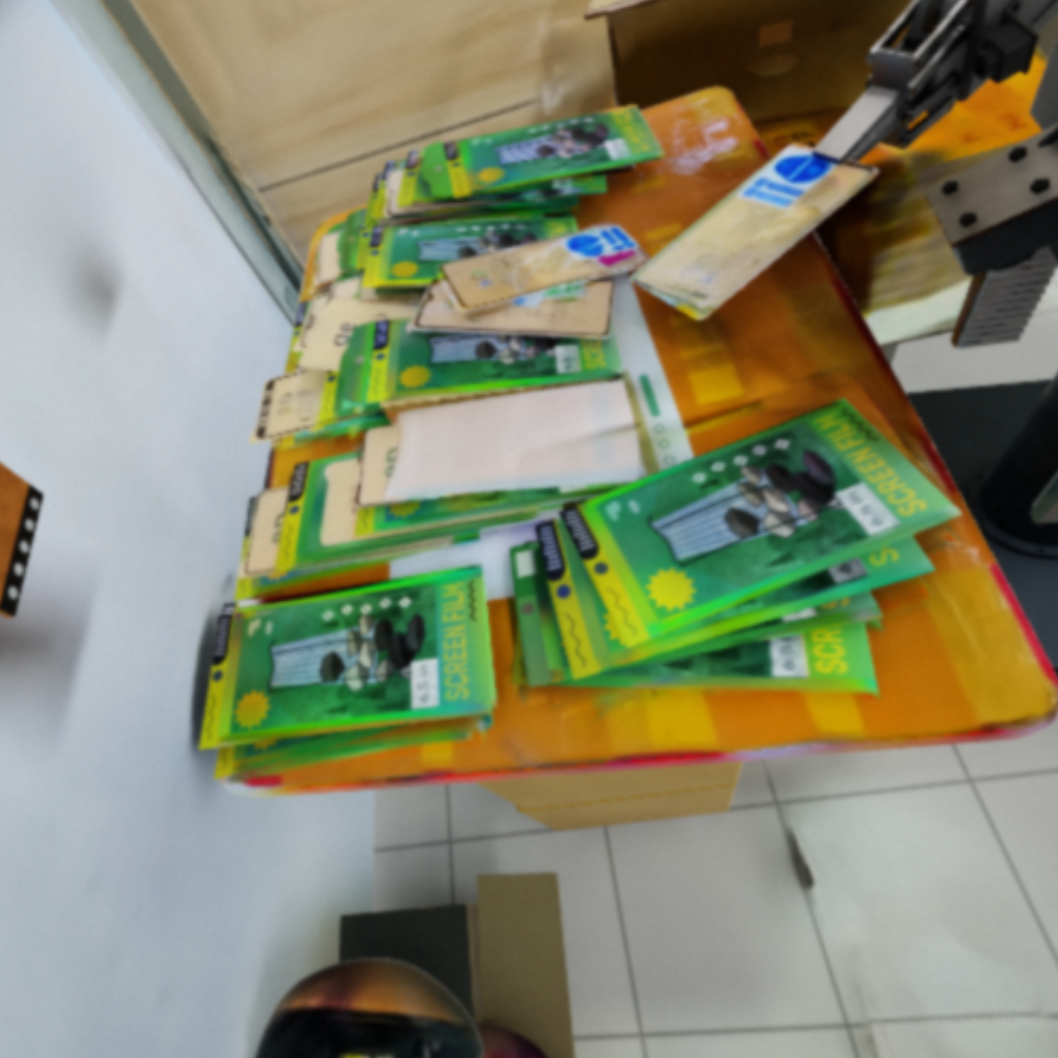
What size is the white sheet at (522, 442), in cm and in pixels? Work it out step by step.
Actual span ≈ 17.0 cm
Edges: (395, 456), (635, 430)
Span in pixels = √((635 - 395)² + (456 - 430)²) = 241 px
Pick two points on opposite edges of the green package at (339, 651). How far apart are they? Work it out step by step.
Actual span ≈ 8.9 cm
Edges: (332, 595), (349, 729)
Span in pixels = √((349 - 332)² + (729 - 595)²) = 135 px
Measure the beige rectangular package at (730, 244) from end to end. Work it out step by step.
Actual span ≈ 15.8 cm
Edges: (663, 300), (830, 162)
Span in pixels = √((830 - 663)² + (300 - 162)²) = 217 px
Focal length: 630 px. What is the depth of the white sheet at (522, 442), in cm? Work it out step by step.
Depth = focal length · actual span / span in pixels = 630 · 17.0 / 241 = 44.4 cm
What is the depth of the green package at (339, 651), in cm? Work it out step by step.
Depth = focal length · actual span / span in pixels = 630 · 8.9 / 135 = 41.5 cm
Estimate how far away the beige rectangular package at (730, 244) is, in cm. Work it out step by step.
Depth = focal length · actual span / span in pixels = 630 · 15.8 / 217 = 45.9 cm
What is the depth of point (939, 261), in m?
0.806
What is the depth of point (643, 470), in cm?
40.2
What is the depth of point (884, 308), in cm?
86.7
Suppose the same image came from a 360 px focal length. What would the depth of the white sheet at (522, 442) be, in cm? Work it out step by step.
Depth = focal length · actual span / span in pixels = 360 · 17.0 / 241 = 25.4 cm
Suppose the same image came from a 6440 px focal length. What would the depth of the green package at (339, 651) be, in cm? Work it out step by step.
Depth = focal length · actual span / span in pixels = 6440 · 8.9 / 135 = 424.6 cm
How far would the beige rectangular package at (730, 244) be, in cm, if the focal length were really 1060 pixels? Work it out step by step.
Depth = focal length · actual span / span in pixels = 1060 · 15.8 / 217 = 77.2 cm
